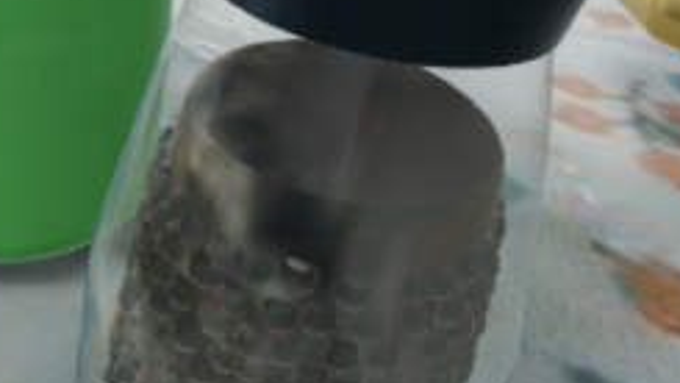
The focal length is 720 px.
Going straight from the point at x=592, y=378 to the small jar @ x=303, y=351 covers 9.2 centimeters.
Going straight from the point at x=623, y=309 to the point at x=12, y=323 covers 12.3 centimeters.
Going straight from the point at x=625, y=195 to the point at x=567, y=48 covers 9.9 centimeters.
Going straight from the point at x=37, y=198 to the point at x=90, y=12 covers 3.4 centimeters.
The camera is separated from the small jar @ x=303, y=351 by 6.7 centimeters.
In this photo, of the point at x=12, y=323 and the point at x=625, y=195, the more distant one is the point at x=625, y=195.
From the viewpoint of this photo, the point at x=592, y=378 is 14.1 centimeters away.
